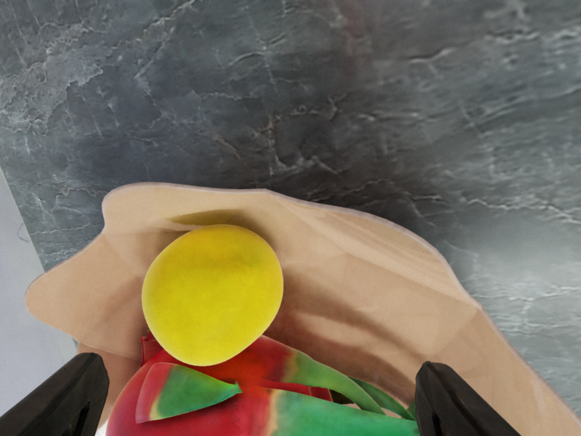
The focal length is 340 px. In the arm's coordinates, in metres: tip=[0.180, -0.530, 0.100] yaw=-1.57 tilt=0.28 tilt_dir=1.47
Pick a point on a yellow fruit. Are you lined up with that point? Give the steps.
Yellow fruit: pixel (214, 318)
Spot straight below the gripper: (309, 240)
Offset right in the picture ≈ -0.027 m
Offset up in the picture ≈ -0.013 m
Picture right, in the arm's axes = (cos(yaw), sin(yaw)) = (cos(-1.57), sin(-1.57)) = (0.001, -1.000)
Picture up, in the arm's axes = (-sin(yaw), cos(yaw)) = (1.000, 0.001)
Move = offset right * picture right + offset up * picture up = -0.027 * (0.001, -1.000) + (-0.013) * (1.000, 0.001) = (-0.013, 0.027) m
Target = tip + move = (0.180, -0.530) + (-0.013, 0.027) = (0.167, -0.503) m
Length of the move = sqrt((-0.013)^2 + 0.027^2) = 0.030 m
Lined up (within 0.02 m)? 0.030 >= 0.02, so no
